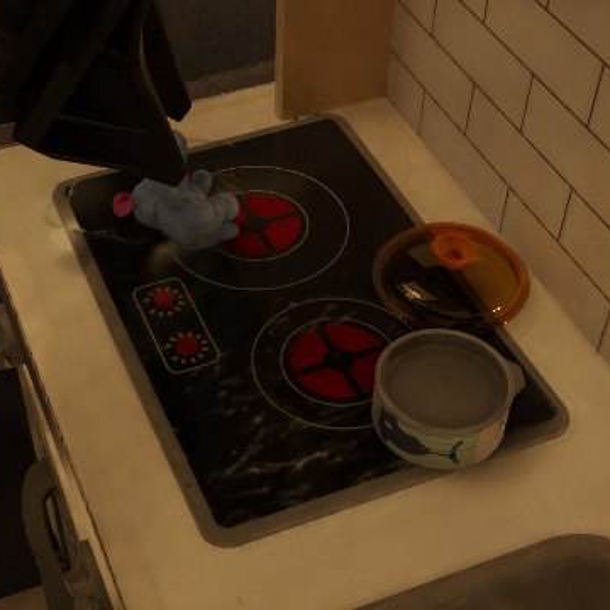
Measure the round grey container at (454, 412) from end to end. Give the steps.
True size ≈ 6.6 cm
Edge pixels: (374, 369), (504, 426)
Size in the image = √((504 - 374)² + (426 - 369)²) = 142 px
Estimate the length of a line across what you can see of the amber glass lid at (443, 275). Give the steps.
True size ≈ 8.6 cm
Edge pixels: (371, 267), (530, 285)
Size in the image = √((530 - 371)² + (285 - 267)²) = 160 px
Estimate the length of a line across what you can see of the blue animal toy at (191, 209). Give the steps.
True size ≈ 6.0 cm
Edge pixels: (137, 218), (238, 203)
Size in the image = √((238 - 137)² + (218 - 203)²) = 102 px
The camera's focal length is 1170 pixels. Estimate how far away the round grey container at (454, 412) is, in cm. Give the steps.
Distance from the camera = focal length × true size / size in the image = 1170 × 6.6 / 142 = 54.4 cm
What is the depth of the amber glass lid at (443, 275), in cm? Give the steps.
Distance from the camera = focal length × true size / size in the image = 1170 × 8.6 / 160 = 62.9 cm
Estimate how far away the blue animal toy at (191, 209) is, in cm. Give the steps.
Distance from the camera = focal length × true size / size in the image = 1170 × 6.0 / 102 = 68.8 cm
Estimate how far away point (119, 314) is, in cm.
63.6
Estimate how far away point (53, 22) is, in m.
0.49
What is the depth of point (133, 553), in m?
0.54
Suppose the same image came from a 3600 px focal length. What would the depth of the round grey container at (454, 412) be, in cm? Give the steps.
Distance from the camera = focal length × true size / size in the image = 3600 × 6.6 / 142 = 167.3 cm
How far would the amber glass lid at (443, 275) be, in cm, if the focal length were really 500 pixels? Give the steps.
Distance from the camera = focal length × true size / size in the image = 500 × 8.6 / 160 = 26.9 cm
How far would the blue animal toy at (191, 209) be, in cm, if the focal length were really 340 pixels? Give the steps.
Distance from the camera = focal length × true size / size in the image = 340 × 6.0 / 102 = 20.0 cm
